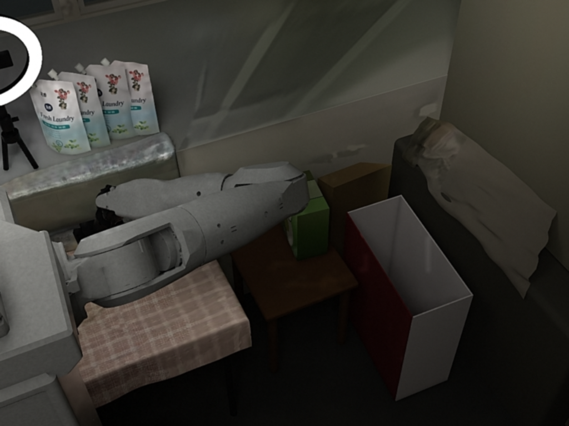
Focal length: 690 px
- Pick the farther one: the ring light located at (x=23, y=85) or the red white storage box located at (x=399, y=315).
- the red white storage box
- What is the distance between the spot at pixel (x=346, y=227) and the small brown stool located at (x=310, y=285), measured point to point, in m?
- 0.23m
- Give me the depth of the refill pouch located at (x=136, y=81). [m]
- 1.85m
- Depth to the small brown stool located at (x=310, y=285), please. [m]
- 2.10m
- Is the distance from the camera to the spot at pixel (x=170, y=382) smaller than the distance from the camera to the spot at pixel (x=501, y=31)? Write 1 for yes and 0 for no.
- 0
- What's the depth of the spot at pixel (x=141, y=381) in this frame, in m?
- 1.76m
